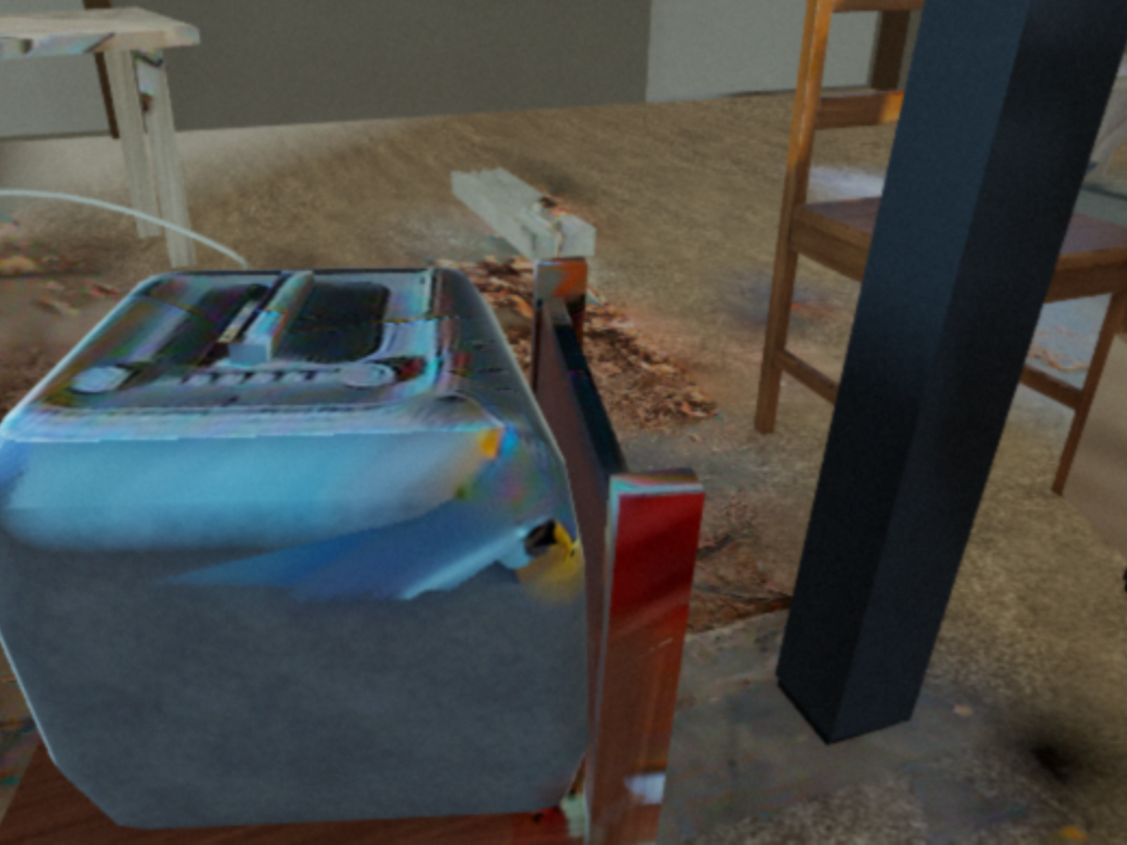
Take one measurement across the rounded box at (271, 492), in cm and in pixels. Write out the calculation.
True span ≈ 37.0 cm
Edge pixels: (261, 268), (287, 822)
Apparent span = √((287 - 261)² + (822 - 268)²) = 555 px
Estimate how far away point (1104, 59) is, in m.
0.73
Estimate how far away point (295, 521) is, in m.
0.45
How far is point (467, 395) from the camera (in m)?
0.48
